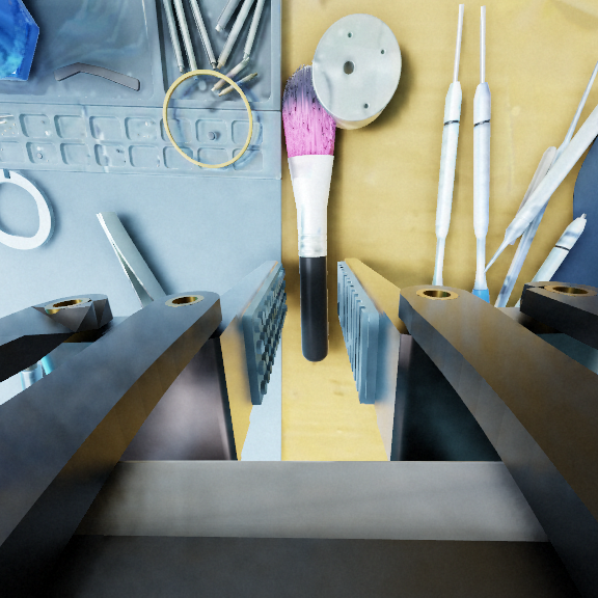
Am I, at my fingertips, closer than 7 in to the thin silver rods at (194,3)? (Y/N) Y.
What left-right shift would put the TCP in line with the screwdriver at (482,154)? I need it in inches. Right: 2.5 in.
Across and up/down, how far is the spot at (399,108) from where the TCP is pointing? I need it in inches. Right: 1.3 in / up: 2.6 in.
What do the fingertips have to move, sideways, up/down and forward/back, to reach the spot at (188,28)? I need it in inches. Left: 1.7 in / up: 3.6 in / forward: 0.4 in.
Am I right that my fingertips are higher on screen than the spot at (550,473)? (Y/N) Y.
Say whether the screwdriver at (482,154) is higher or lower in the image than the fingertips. Higher.
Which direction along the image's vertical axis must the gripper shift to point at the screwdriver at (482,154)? Up.
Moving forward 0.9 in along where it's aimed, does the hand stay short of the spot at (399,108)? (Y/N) N.
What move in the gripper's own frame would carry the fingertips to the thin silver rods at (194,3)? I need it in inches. Left: 1.6 in / up: 3.8 in / forward: 0.3 in.
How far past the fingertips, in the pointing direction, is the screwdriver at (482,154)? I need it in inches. 0.3 in.
